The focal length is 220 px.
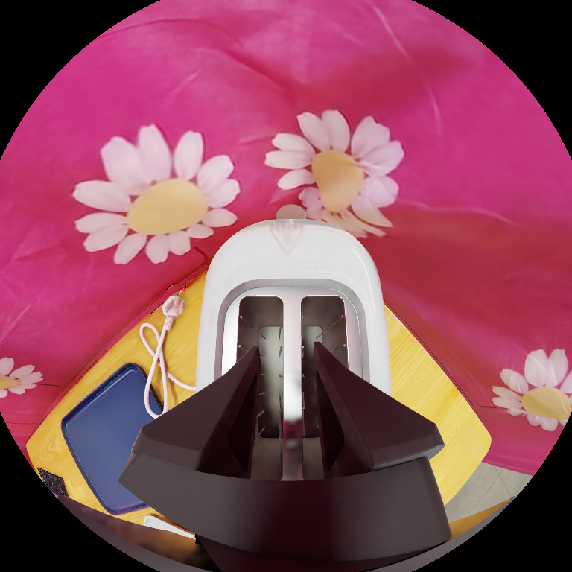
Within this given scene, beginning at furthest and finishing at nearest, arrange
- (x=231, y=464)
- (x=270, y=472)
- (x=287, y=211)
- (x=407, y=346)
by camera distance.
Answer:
1. (x=407, y=346)
2. (x=287, y=211)
3. (x=270, y=472)
4. (x=231, y=464)

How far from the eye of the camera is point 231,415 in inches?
2.20

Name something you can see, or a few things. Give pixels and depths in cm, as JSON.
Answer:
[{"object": "toaster power cord", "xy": [147, 387], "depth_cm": 22.6}]

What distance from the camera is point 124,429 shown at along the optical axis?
22.0cm

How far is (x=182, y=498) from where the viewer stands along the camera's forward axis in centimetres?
2.4

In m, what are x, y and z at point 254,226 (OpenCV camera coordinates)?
(-0.024, -0.045, 0.157)

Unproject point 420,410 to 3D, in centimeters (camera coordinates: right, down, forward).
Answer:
(19.8, 18.4, 23.6)

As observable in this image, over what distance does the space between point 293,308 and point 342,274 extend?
4.0 cm

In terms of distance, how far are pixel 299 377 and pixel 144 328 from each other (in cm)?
28.6

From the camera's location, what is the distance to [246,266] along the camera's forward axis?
14.2cm

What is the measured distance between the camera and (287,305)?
0.145 m

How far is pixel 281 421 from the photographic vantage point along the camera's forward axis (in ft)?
0.671

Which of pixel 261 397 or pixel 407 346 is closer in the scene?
pixel 261 397

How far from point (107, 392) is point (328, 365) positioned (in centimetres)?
38.7

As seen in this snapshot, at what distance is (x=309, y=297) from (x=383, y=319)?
0.053 metres

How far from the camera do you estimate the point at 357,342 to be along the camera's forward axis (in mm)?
134

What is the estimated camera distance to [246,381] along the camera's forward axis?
0.077 meters

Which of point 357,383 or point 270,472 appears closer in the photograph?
point 357,383
